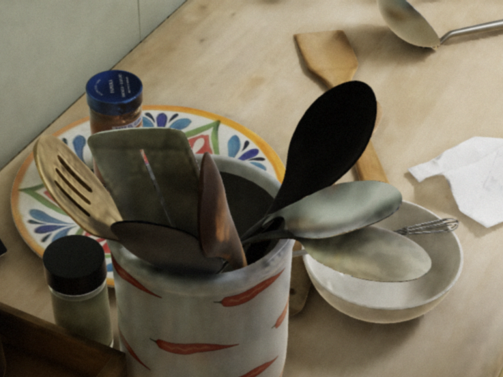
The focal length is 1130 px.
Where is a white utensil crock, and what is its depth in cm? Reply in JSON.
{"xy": [166, 328], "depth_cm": 83.8}
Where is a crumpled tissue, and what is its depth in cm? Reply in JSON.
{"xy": [501, 186], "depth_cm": 114.7}
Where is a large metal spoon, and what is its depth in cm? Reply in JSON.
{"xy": [347, 200], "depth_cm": 79.7}
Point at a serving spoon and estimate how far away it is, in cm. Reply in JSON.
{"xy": [362, 255], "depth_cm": 75.3}
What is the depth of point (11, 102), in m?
1.11
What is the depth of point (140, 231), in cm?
72.4
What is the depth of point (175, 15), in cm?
134.8
